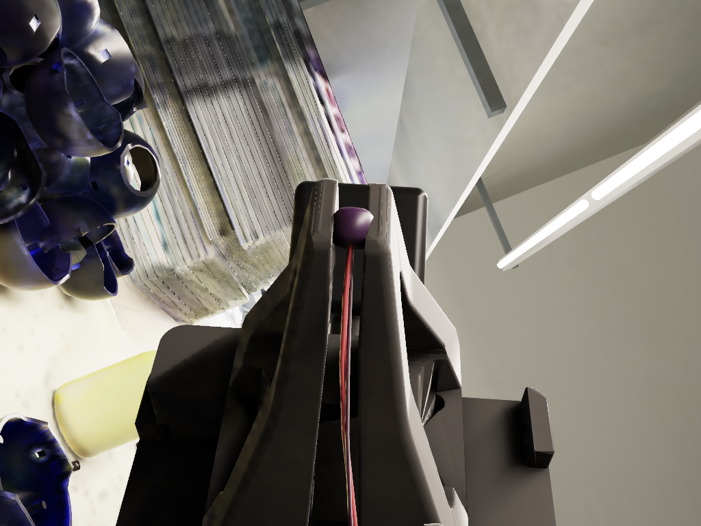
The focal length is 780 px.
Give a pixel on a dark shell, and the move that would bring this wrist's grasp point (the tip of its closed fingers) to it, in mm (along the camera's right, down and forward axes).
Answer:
(96, 280), offset (-189, -30, 467)

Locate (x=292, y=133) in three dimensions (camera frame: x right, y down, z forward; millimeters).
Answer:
(-60, -134, 809)

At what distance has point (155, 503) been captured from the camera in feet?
0.603

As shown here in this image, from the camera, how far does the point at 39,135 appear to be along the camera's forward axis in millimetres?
463

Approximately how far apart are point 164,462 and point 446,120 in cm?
145.1

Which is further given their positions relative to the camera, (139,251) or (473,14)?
(473,14)

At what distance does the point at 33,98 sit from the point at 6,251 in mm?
90

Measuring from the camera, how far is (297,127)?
0.809m

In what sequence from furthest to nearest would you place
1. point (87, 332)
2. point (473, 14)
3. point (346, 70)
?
point (346, 70) > point (473, 14) > point (87, 332)

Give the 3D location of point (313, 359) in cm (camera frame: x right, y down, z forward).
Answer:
(-0.6, 1.5, 11.9)

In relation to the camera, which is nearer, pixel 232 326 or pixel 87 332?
pixel 87 332

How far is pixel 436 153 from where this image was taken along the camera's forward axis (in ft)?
5.899

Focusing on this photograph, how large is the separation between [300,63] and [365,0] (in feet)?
2.061

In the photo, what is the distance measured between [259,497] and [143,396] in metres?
0.074

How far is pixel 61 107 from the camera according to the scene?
446 mm

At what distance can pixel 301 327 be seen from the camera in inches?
4.58

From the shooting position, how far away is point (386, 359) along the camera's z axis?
118mm

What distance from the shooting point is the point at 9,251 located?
45.4 cm
